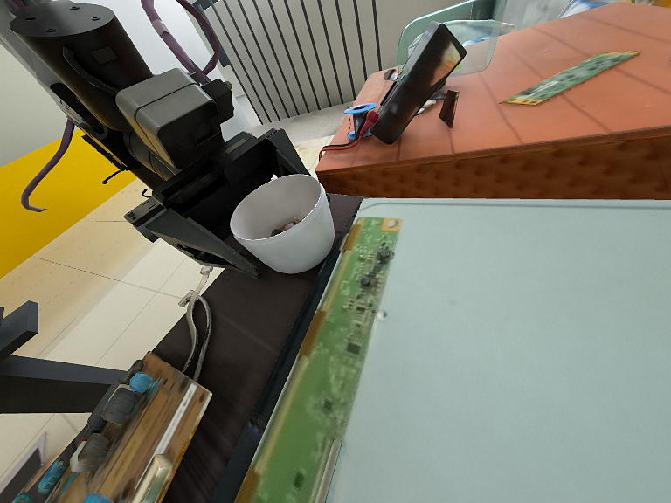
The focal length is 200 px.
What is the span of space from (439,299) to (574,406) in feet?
0.203

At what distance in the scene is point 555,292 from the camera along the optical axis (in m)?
0.105

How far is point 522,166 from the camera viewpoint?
0.211 m

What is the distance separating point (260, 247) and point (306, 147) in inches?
52.10

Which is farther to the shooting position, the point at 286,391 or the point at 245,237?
the point at 245,237

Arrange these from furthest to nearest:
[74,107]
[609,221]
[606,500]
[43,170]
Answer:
[43,170]
[74,107]
[609,221]
[606,500]

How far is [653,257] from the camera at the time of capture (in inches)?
4.05

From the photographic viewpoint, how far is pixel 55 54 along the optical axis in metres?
0.125

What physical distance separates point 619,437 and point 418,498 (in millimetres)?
77

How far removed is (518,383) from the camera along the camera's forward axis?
88mm

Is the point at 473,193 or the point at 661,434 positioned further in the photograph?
the point at 473,193

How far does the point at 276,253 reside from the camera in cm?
14.2

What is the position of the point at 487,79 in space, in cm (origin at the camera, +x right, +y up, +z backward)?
(24.3, 27.5, -31.4)

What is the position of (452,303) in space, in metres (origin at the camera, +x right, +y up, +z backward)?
(0.068, -0.030, -0.115)

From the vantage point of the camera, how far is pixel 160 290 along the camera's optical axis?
2.680 feet

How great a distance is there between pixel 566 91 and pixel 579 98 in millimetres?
25

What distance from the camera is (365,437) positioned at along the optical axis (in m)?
0.090
